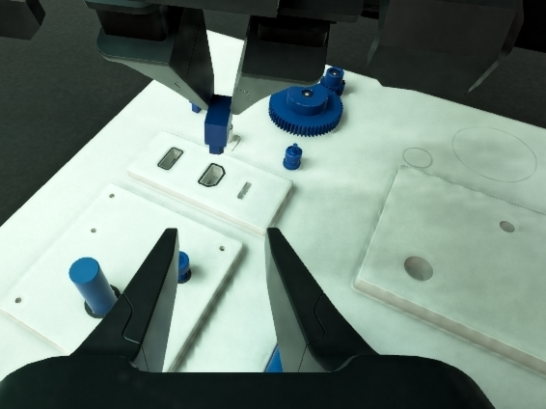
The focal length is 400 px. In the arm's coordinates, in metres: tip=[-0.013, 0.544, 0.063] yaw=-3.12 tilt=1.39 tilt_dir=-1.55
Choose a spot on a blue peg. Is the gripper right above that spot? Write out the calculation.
Blue peg: pixel (99, 286)
Going straight down, the gripper lands at: (222, 336)
Gap right in the image ≈ -0.065 m
Gap up in the image ≈ 0.013 m
Image right, in the arm's axes = (cos(yaw), sin(yaw)) = (cos(-3.12), sin(-3.12)) = (-1.000, -0.022)
Image up, in the arm's axes = (-sin(yaw), cos(yaw)) = (0.022, -1.000)
Move = gap right × image right + gap up × image up = -0.065 × (-1.000, -0.022) + 0.013 × (0.022, -1.000) = (0.065, -0.012) m
Target = tip + move = (-0.013, 0.544) + (0.065, -0.012) = (0.052, 0.532) m
Length of the move = √(0.065² + (-0.012)²) = 0.066 m
Lined up (within 0.02 m)? 0.066 ≥ 0.02, so no
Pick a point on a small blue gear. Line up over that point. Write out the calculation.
Small blue gear: pixel (330, 80)
Going straight down, the gripper lands at: (222, 336)
Gap right in the image ≈ 0.098 m
Gap up in the image ≈ 0.219 m
Image right, in the arm's axes = (cos(yaw), sin(yaw)) = (cos(-3.12), sin(-3.12)) = (-1.000, -0.022)
Image up, in the arm's axes = (-sin(yaw), cos(yaw)) = (0.022, -1.000)
Move = gap right × image right + gap up × image up = 0.098 × (-1.000, -0.022) + 0.219 × (0.022, -1.000) = (-0.093, -0.221) m
Target = tip + move = (-0.013, 0.544) + (-0.093, -0.221) = (-0.106, 0.323) m
Length of the move = √((-0.093)² + (-0.221)²) = 0.240 m
Lined up before the move (within 0.02 m)? 0.240 ≥ 0.02, so no
